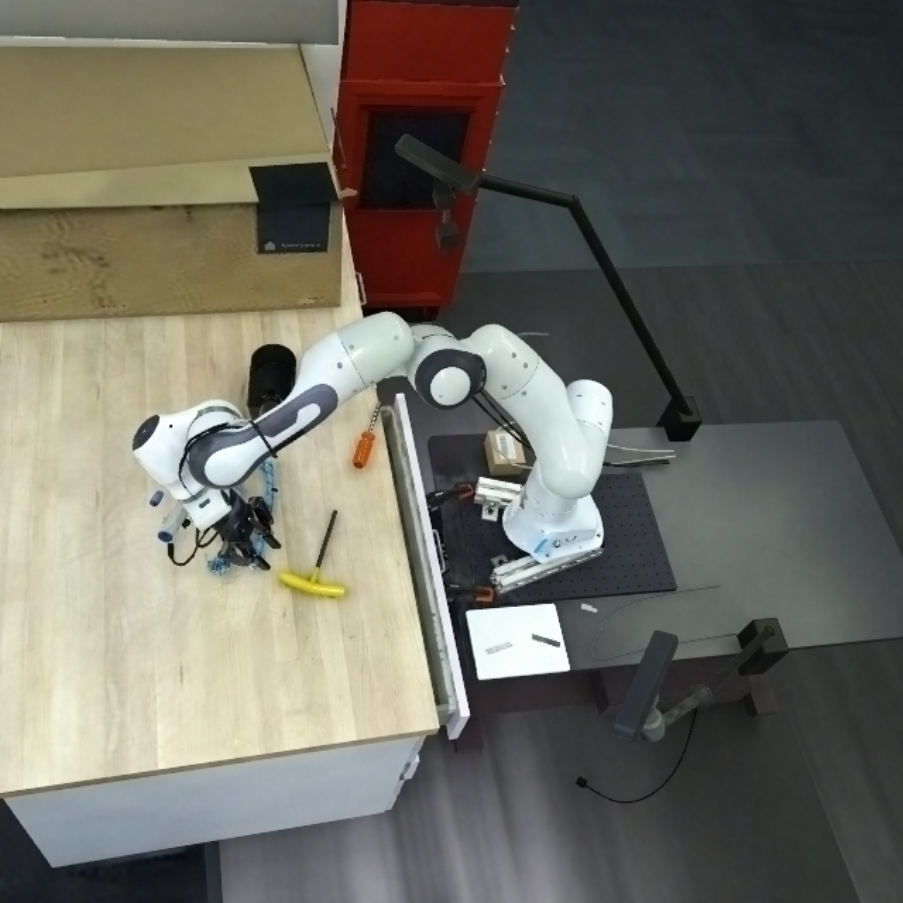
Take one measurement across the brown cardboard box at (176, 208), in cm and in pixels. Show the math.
Physical size: about 62.3 cm
Edges: (173, 48), (179, 314)
Apparent size = sqrt((179 - 173)^2 + (314 - 48)^2) = 266 px
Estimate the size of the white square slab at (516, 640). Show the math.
Physical size: about 19.8 cm
Edges: (471, 645), (562, 636)
Apparent size = sqrt((562 - 471)^2 + (645 - 636)^2) = 91 px
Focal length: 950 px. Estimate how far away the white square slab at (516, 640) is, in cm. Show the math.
Depth = focal length * physical size / apparent size = 950 * 19.8 / 91 = 206.7 cm
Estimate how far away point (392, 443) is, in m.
2.190
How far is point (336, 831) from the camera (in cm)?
239.3
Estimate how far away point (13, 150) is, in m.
1.902
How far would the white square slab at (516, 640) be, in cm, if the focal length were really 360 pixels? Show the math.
Depth = focal length * physical size / apparent size = 360 * 19.8 / 91 = 78.3 cm
